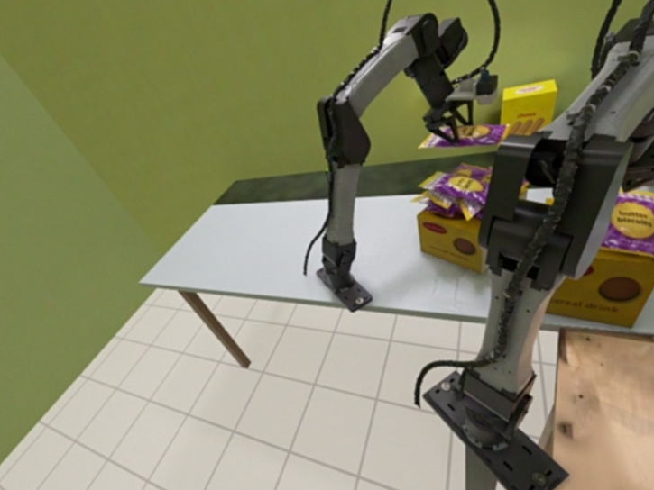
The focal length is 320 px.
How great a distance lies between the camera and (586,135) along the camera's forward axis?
0.936 feet

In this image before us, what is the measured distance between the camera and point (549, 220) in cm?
28.1

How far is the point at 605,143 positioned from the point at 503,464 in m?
0.480

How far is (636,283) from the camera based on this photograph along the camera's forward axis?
0.540 metres

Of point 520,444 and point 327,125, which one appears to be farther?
point 327,125

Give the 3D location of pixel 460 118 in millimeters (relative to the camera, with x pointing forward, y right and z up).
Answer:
(800, 325, 297)

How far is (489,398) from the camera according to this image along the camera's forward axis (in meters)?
0.447

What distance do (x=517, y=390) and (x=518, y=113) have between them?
2.733ft

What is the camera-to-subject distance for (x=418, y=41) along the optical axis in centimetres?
65.3

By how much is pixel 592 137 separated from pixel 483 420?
1.320ft

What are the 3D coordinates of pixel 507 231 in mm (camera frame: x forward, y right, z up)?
(331, 184, 12)

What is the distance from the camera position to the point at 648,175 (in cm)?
48.1

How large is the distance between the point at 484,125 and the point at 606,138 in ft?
1.770

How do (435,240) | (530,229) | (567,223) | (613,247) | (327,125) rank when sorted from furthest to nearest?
(435,240) > (327,125) > (613,247) > (530,229) > (567,223)

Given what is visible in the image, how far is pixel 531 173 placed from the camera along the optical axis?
32.0cm

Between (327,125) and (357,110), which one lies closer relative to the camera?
(357,110)

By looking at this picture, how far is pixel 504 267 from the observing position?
0.354 m
